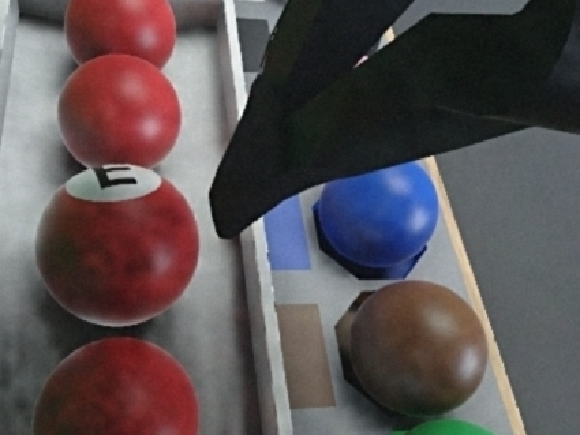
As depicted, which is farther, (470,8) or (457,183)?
(470,8)

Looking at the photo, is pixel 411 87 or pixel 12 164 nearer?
pixel 411 87

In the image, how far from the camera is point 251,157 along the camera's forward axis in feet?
0.324

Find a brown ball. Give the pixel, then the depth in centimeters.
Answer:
[410, 372], 12.0 centimeters

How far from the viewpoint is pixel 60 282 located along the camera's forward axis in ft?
0.350

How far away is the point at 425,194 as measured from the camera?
0.461 ft

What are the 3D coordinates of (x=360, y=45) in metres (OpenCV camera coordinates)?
(0.011, -0.027, 0.092)

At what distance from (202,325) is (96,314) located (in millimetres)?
28

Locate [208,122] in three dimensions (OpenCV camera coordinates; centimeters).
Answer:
(-2.3, -2.6, 15.9)

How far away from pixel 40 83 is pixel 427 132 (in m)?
0.118

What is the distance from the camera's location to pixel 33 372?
0.116 metres

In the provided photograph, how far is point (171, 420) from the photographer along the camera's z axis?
9.6cm

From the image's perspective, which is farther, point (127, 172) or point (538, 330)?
point (538, 330)

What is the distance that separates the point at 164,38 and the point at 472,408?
117 millimetres

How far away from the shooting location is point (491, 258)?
0.211 m

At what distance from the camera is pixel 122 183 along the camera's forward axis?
10.9 centimetres

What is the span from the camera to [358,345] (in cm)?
12.8

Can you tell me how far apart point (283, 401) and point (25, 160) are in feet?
0.280
